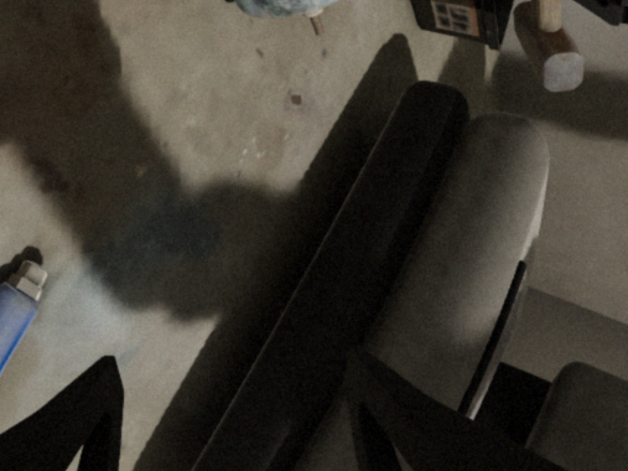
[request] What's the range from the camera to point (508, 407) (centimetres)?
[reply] 49.9 centimetres.
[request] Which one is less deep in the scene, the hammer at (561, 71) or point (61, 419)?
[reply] Point (61, 419).
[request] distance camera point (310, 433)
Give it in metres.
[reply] 0.309 metres.
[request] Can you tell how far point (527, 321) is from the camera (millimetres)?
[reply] 1522 millimetres.
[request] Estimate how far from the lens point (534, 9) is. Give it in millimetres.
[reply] 324 millimetres.
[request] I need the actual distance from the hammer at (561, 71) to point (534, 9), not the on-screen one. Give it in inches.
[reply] 2.2 inches.
